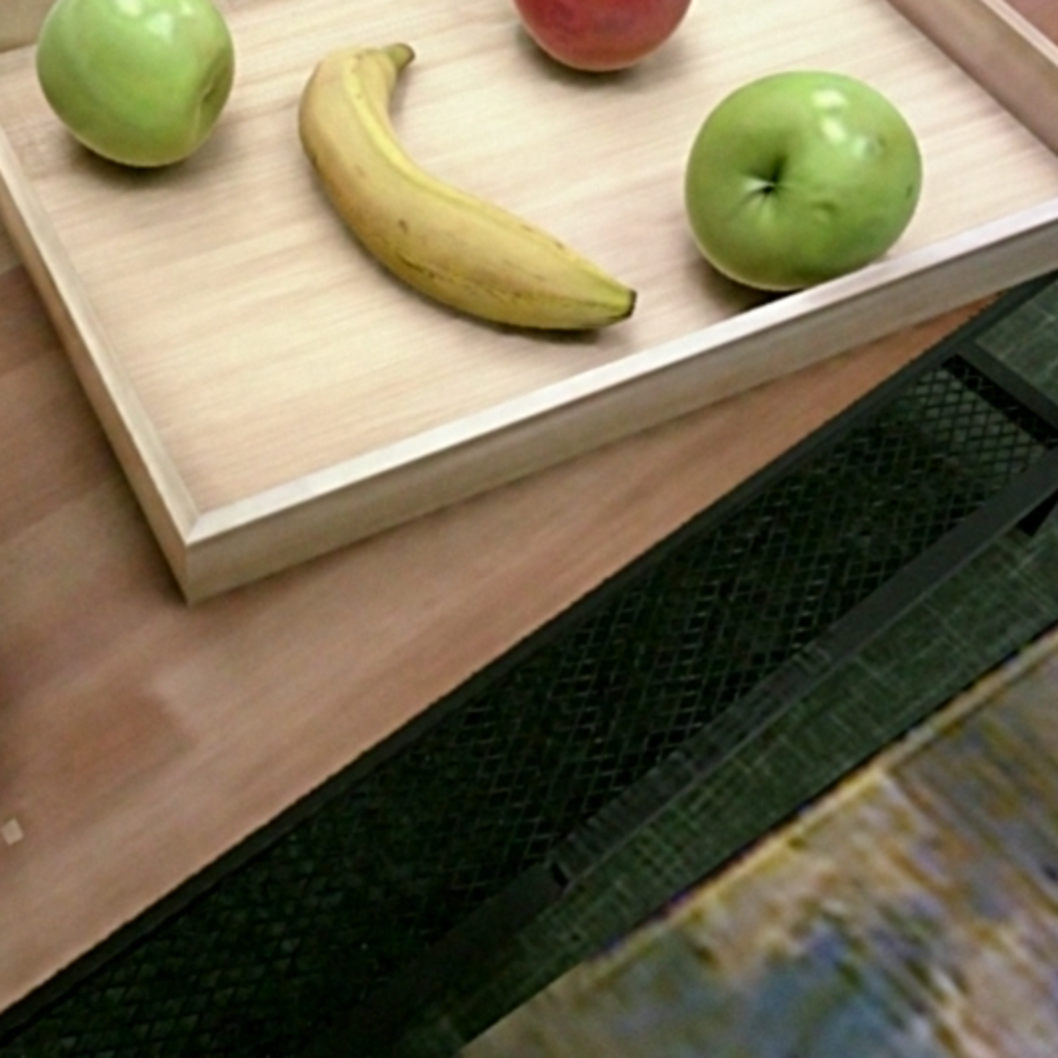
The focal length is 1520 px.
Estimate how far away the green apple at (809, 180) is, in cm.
51.9
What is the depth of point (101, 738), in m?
0.46
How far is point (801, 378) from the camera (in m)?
0.55
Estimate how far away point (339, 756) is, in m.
0.46
